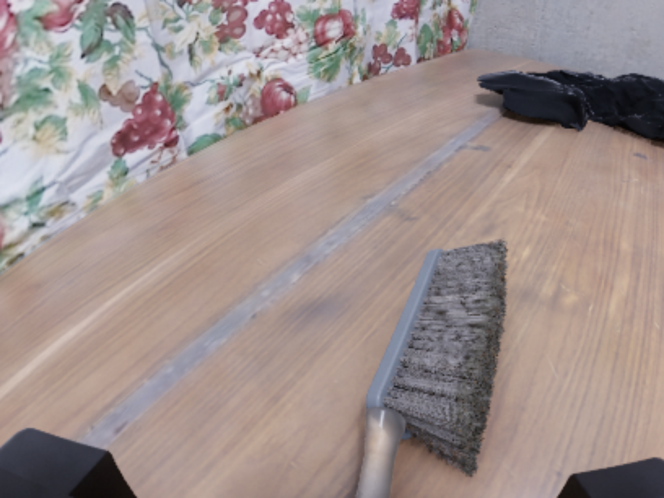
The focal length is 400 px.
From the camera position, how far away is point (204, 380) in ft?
0.706

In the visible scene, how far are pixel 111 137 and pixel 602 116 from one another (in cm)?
67.6

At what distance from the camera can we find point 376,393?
16.2cm

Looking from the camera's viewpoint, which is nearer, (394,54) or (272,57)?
(272,57)

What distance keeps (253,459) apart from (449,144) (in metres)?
0.385

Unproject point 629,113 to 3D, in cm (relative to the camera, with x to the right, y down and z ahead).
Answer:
(45.5, -22.1, 47.4)

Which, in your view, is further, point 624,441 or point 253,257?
point 253,257

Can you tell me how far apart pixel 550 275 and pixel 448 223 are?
93 millimetres

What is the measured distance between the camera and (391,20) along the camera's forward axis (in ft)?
2.299

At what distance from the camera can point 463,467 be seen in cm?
15.9

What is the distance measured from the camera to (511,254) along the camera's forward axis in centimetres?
27.6

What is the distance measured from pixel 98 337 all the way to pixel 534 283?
1.015ft

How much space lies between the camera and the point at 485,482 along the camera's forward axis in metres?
0.152

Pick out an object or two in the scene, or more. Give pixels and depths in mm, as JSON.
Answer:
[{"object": "grey brush", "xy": [449, 386], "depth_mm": 164}, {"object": "crumpled black cloth", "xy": [591, 96], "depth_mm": 504}]

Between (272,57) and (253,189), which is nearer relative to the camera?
(253,189)

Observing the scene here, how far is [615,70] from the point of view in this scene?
717 millimetres

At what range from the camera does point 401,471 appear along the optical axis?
164mm

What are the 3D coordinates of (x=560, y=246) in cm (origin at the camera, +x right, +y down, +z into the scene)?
(17.9, -0.4, 27.8)
